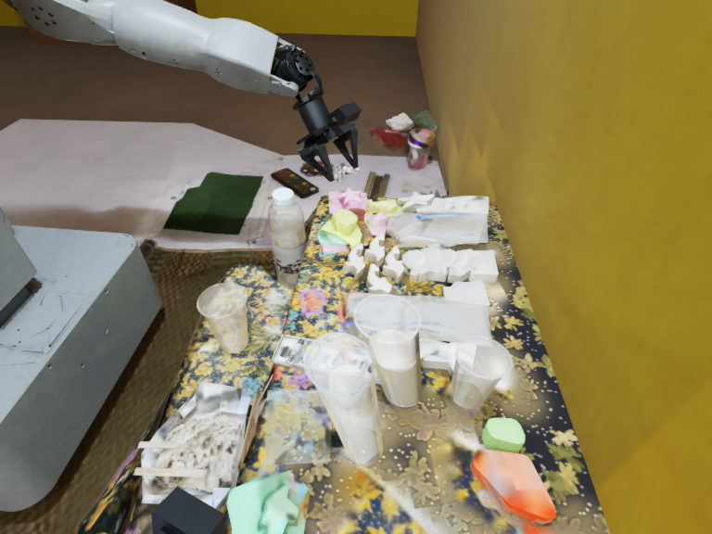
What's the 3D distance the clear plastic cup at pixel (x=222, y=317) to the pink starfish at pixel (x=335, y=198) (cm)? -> 36.7 centimetres
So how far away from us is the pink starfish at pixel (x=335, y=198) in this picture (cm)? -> 90.8 centimetres
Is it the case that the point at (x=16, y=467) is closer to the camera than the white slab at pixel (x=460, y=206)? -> Yes
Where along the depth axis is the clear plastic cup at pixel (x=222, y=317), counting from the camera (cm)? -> 67.6 centimetres
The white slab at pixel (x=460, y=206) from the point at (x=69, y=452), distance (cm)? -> 86.2 centimetres
